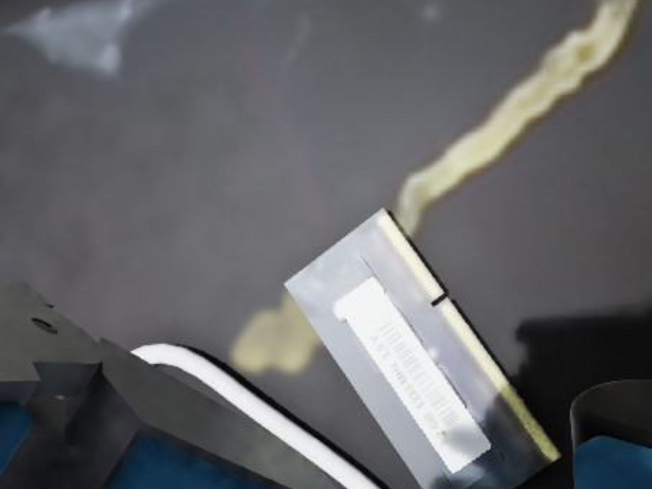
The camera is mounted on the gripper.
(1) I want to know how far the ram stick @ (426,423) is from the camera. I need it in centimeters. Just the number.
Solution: 21.4
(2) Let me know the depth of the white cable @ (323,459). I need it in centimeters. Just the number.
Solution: 21.8
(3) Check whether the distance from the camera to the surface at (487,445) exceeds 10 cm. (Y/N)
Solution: Y
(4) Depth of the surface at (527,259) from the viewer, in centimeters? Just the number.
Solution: 21.3
